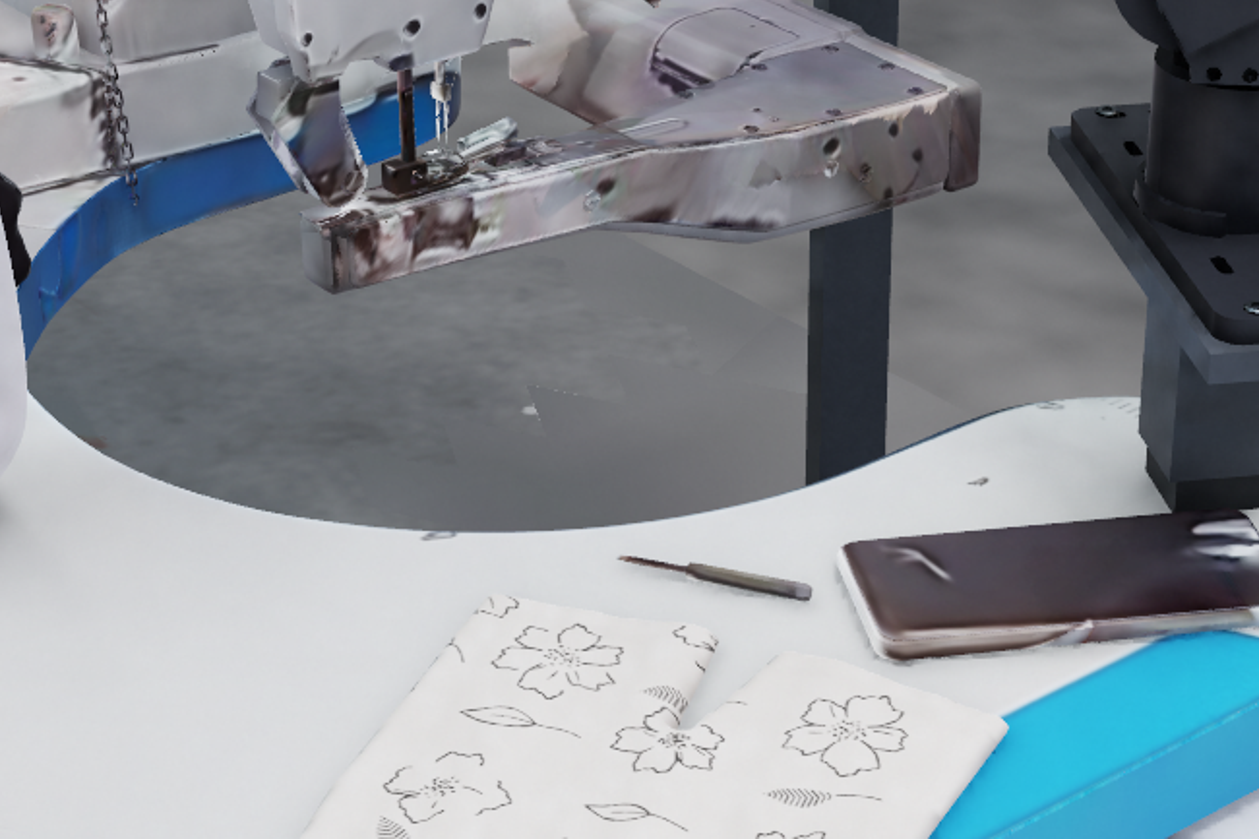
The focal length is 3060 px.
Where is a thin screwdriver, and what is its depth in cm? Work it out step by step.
Position in the image: (795, 591)
Edges: (616, 556), (811, 593)
Size in pixels = √((811 − 616)² + (593 − 556)²) = 198 px
Actual size ≈ 7.9 cm
Distance = focal length × actual size / size in pixels = 3060 × 7.9 / 198 = 122.1 cm
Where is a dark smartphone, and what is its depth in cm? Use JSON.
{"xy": [1000, 591], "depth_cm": 114.1}
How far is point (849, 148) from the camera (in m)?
1.511
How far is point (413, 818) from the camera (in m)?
1.018
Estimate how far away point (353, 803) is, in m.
1.025
